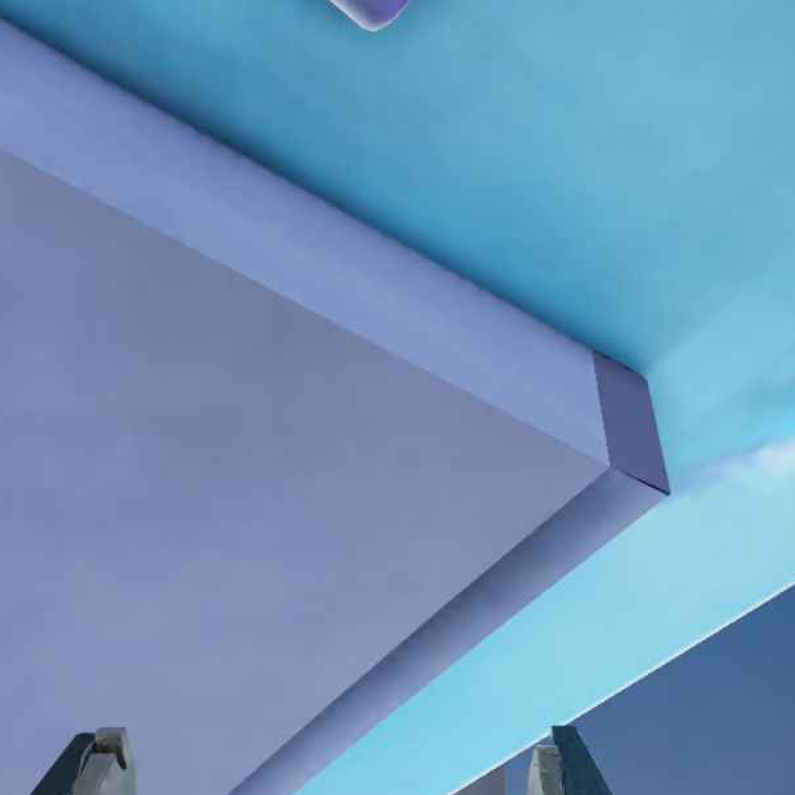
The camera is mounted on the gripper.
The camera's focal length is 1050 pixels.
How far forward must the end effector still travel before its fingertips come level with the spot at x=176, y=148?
7.7 cm.
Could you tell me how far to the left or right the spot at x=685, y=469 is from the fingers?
6.0 cm right.
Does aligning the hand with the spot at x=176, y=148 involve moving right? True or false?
False.
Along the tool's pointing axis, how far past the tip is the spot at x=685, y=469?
8.0 cm.
